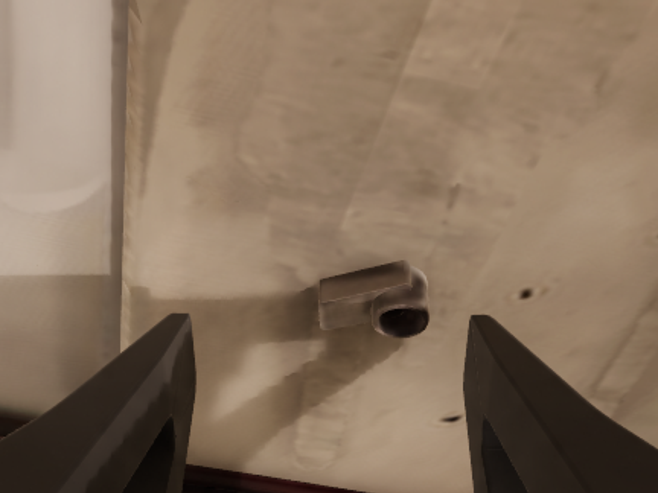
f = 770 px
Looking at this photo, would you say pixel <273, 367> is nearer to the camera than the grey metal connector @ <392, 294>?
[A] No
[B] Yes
[A]
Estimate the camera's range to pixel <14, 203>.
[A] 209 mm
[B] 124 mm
[B]
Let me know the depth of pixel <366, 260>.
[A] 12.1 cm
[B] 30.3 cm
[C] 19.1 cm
[A]
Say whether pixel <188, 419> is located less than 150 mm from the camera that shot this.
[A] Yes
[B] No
[A]
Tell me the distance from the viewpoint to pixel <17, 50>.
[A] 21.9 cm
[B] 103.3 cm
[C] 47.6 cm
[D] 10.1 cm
[D]
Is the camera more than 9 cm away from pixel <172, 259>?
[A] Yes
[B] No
[A]
